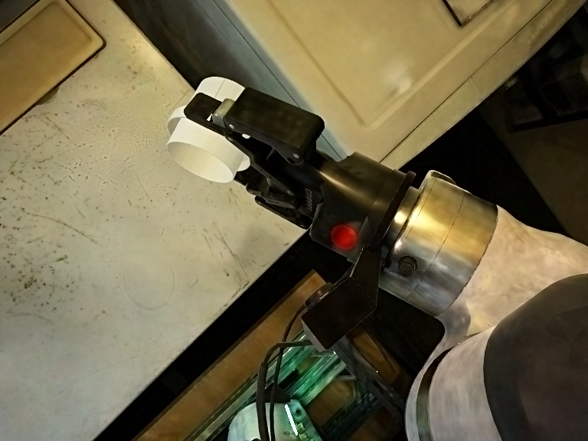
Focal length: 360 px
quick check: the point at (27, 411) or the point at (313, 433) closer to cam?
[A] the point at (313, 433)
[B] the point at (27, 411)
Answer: [B]
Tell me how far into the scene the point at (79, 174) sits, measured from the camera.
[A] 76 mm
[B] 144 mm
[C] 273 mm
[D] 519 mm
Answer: [D]
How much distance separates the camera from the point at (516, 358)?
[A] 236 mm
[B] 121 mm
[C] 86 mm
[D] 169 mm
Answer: [B]
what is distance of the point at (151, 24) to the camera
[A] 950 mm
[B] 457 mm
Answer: [A]
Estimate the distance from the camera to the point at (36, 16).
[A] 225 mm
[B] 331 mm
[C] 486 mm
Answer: [C]
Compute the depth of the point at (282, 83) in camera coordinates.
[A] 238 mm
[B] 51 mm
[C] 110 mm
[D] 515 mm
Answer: [D]
